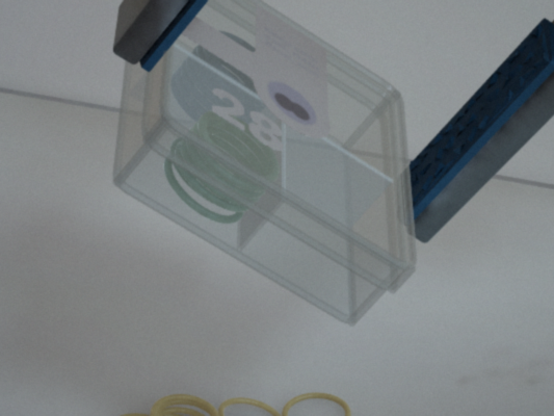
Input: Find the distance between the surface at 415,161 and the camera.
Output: about 20.6 inches
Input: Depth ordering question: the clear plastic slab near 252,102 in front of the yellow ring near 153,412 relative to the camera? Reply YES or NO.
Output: YES
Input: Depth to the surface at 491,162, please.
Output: about 19.9 inches
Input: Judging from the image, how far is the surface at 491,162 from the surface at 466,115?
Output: about 0.6 inches
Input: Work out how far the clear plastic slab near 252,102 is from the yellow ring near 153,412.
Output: about 7.9 inches
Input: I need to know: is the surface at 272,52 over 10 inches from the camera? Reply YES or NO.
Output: YES
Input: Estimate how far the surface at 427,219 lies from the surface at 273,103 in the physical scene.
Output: about 1.7 inches
